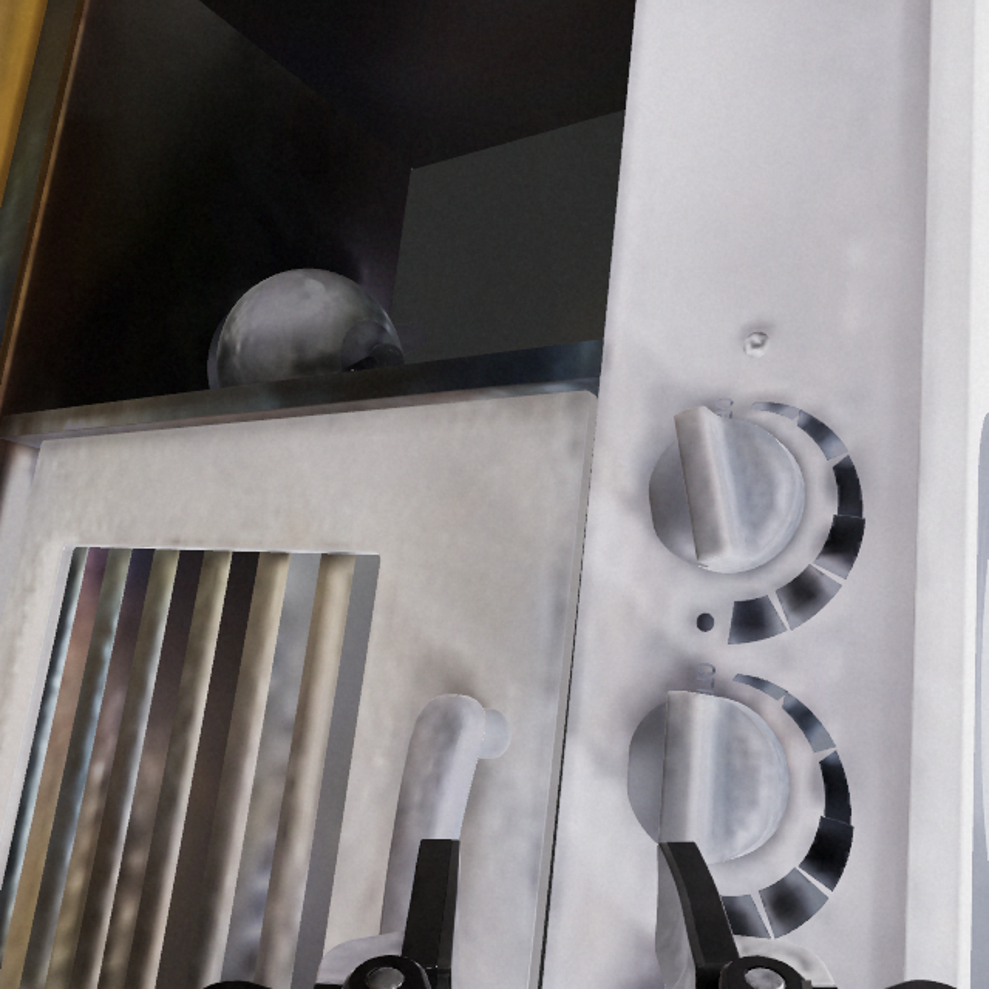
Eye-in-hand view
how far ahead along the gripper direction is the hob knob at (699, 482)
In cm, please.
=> Close to 6.5cm.
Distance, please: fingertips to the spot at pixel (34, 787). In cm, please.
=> The spot at pixel (34, 787) is 32.4cm away.
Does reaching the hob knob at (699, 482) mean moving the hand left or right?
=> For the hob knob at (699, 482), it's right.
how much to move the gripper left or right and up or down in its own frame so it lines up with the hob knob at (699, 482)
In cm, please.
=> The gripper should go 3.9cm right and 6.6cm up.
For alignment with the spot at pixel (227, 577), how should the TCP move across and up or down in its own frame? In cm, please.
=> The gripper should go 11.5cm left and 1.6cm up.
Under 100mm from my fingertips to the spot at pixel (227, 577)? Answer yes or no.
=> no
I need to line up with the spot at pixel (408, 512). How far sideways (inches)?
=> Approximately 1.6in left.
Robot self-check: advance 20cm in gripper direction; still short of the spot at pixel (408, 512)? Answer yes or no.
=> no
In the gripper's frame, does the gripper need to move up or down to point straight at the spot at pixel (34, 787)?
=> Go down.
